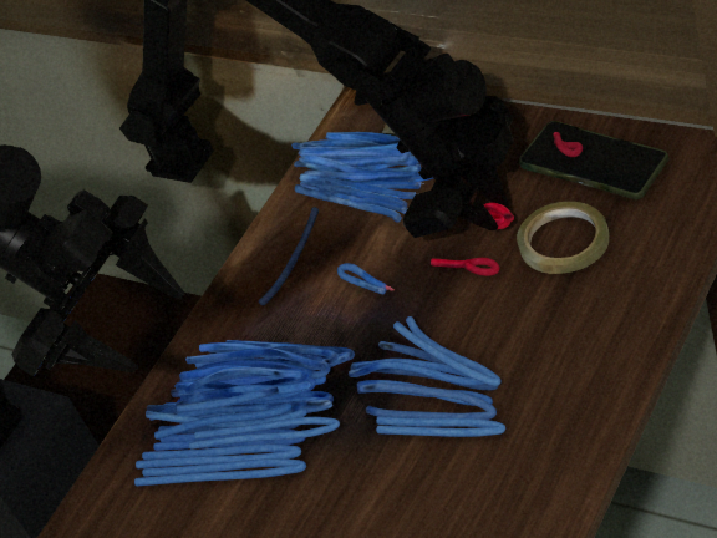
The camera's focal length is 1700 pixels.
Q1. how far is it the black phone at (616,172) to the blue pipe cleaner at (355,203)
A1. about 0.31 m

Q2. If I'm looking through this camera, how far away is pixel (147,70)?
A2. about 2.01 m

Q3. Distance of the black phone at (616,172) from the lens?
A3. about 1.93 m

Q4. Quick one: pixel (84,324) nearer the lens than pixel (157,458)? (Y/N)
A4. N

